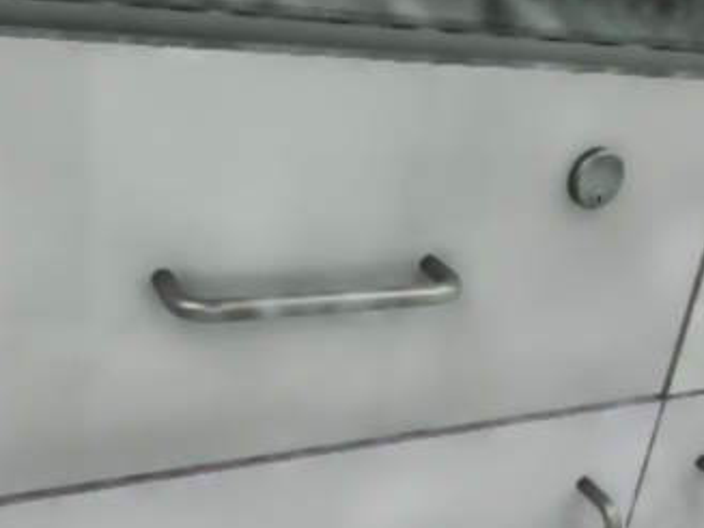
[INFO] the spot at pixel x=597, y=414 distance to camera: 40.7 centimetres
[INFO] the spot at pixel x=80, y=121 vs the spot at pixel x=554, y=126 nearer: The spot at pixel x=80, y=121
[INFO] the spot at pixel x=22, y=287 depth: 27.3 centimetres
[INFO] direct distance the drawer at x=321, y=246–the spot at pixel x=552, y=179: 9.9 centimetres
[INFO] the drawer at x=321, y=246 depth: 31.1 centimetres
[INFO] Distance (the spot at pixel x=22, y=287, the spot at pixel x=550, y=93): 19.7 centimetres
